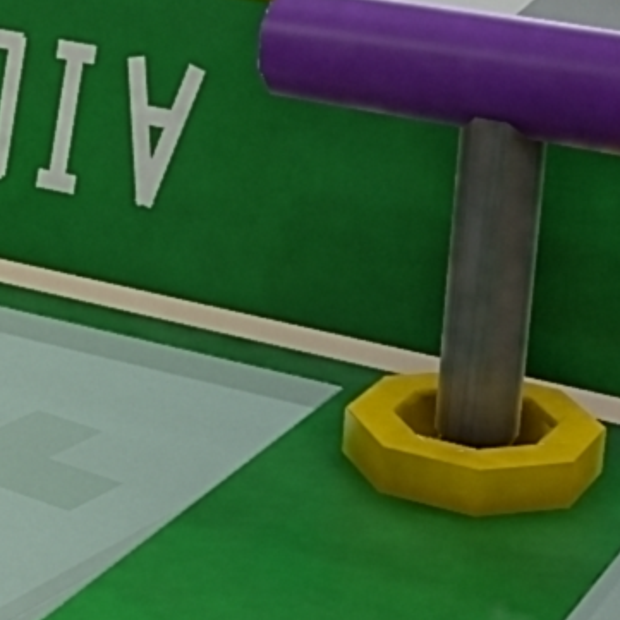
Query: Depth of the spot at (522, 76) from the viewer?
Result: Roughly 29.8 cm.
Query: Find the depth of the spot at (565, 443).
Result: The depth is 31.8 cm.
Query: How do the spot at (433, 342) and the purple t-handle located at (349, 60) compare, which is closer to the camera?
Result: The purple t-handle located at (349, 60) is nearer the lens.
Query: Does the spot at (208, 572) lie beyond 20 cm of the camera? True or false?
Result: true
